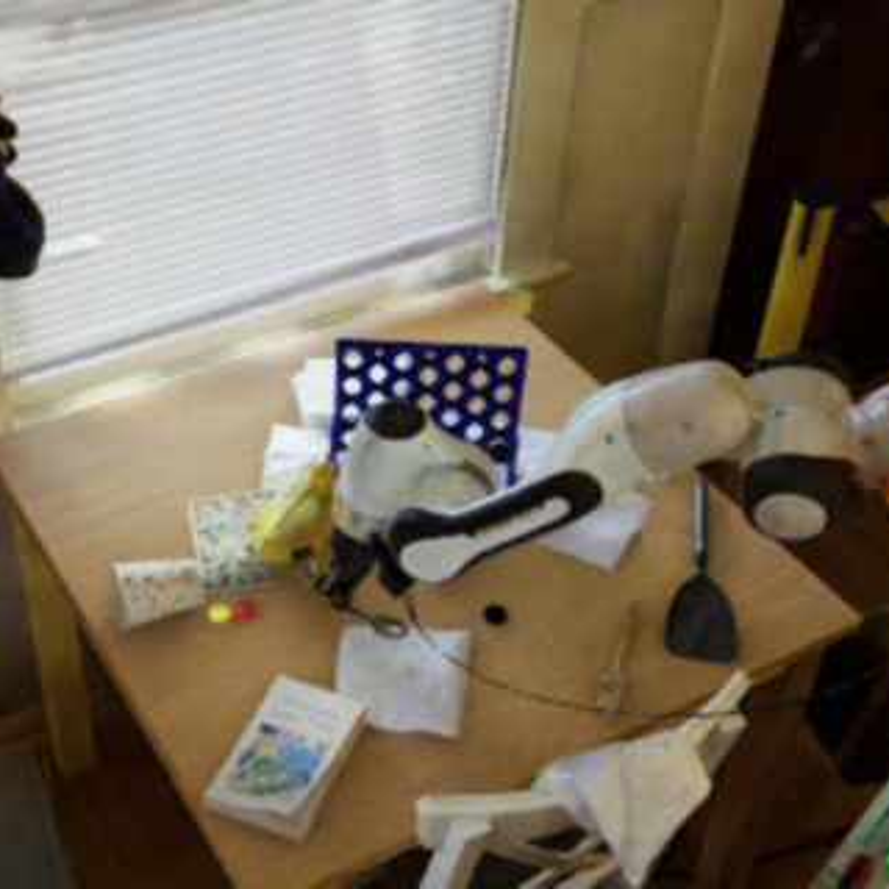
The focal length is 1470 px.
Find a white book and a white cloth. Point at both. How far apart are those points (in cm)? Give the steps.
White book: pixel (273, 762), depth ≈ 173.7 cm
White cloth: pixel (618, 790), depth ≈ 154.3 cm
Difference in the image plane ≈ 36.6 cm
Depth difference = 173.7 - 154.3 = 19.4 cm
Total distance = sqrt(difference in the image plane^2 + depth difference^2) = sqrt(36.6^2 + 19.4^2) = 41.4 cm
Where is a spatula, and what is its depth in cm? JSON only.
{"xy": [707, 612], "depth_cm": 192.6}
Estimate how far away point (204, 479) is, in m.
2.165
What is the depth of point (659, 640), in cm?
192.6
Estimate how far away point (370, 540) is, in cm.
175.8
